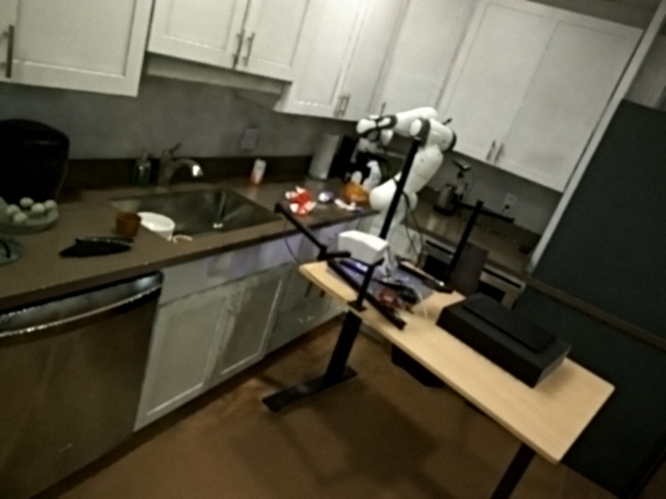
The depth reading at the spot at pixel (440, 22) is 3.01m.
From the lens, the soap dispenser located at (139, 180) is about 2.15m away.
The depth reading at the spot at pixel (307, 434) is 2.43m.
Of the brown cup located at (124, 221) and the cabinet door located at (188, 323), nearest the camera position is the brown cup.
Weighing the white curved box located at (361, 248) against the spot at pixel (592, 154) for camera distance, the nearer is the white curved box located at (361, 248).
